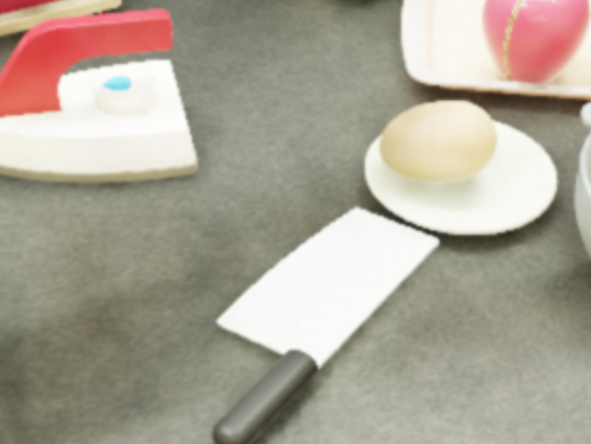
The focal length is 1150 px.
Which one is deeper in the image, the toy iron at column 112, row 120 or the spot at pixel column 291, row 18?
The spot at pixel column 291, row 18

depth from camera for the knife at column 301, row 316
Roughly 52.1 cm

What's the depth to the brown egg at column 421, row 131?
Roughly 57.6 cm

